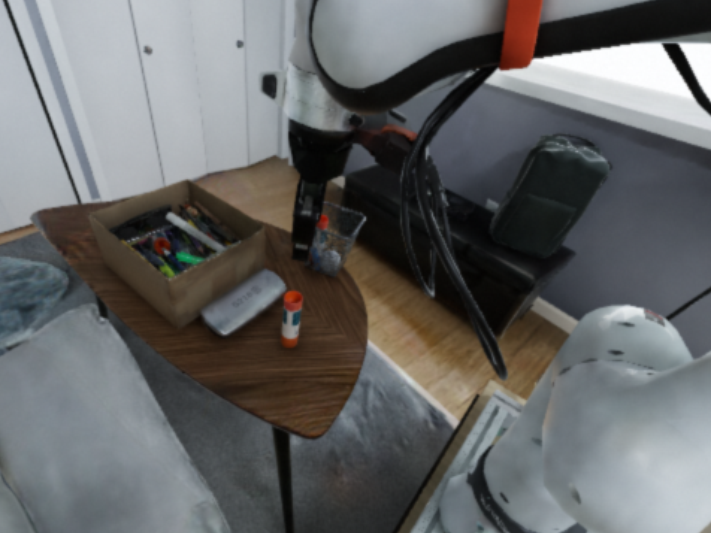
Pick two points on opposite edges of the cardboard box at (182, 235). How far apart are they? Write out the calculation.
Physical size ~ 22.9 cm
Opposite edges: (124, 279), (227, 203)
Apparent size = sqrt((227 - 124)**2 + (279 - 203)**2) = 128 px
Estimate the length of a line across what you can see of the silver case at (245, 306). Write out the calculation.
Physical size ~ 6.7 cm
Opposite edges: (233, 287), (254, 319)
Apparent size = sqrt((254 - 233)**2 + (319 - 287)**2) = 38 px
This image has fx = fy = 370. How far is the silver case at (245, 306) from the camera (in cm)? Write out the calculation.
Distance from the camera = focal length * physical size / apparent size = 370 * 6.7 / 38 = 65.2 cm
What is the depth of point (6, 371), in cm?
87.4
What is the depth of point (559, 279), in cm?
195.6
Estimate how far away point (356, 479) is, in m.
0.916
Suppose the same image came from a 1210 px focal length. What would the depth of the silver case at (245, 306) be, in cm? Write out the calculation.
Distance from the camera = focal length * physical size / apparent size = 1210 * 6.7 / 38 = 213.3 cm
